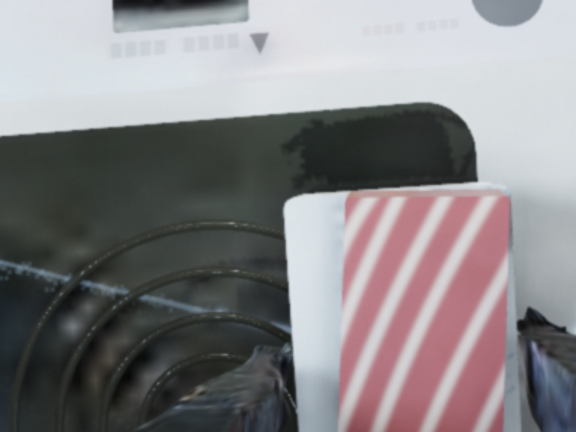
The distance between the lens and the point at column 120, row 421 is 0.18 m.
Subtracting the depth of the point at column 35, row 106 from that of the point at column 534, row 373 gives -0.04 m.
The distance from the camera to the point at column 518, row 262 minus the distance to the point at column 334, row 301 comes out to 0.03 m.
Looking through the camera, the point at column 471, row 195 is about 0.13 m away.
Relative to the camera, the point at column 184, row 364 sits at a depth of 0.18 m.
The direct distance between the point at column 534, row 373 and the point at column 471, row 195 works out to 0.03 m.
